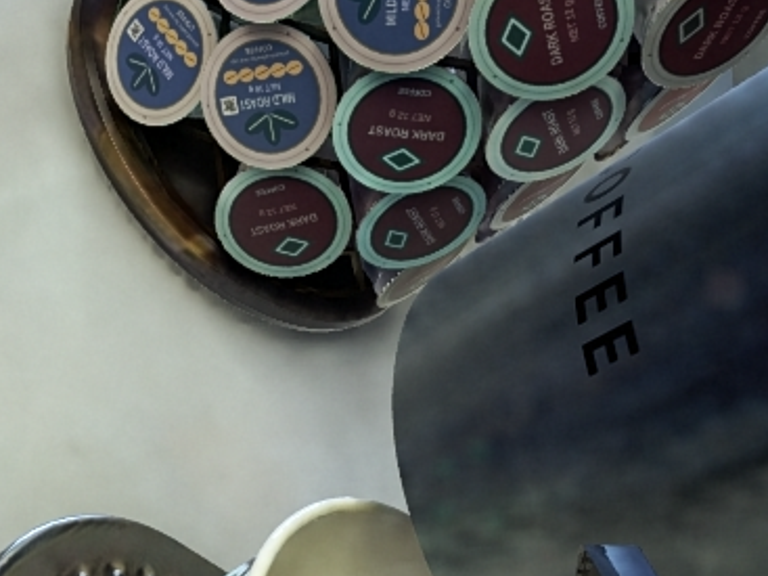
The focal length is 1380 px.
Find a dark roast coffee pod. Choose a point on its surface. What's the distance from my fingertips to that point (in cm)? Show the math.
Where the fingertips would meet: pixel (224, 575), depth ≈ 18.5 cm
Dark roast coffee pod: pixel (520, 38), depth ≈ 43.1 cm
Forward = object depth − fingertip depth = 43.1 − 18.5 = 24.6 cm
Right of the fingertips ≈ 9.3 cm
Down from the fingertips ≈ -13.9 cm
Straight-line distance = √(forward² + right² + down²) = √(24.6² + 9.3² + (-13.9)²) = 29.7 cm
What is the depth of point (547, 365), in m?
0.229
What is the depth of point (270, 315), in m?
0.556
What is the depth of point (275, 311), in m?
0.554
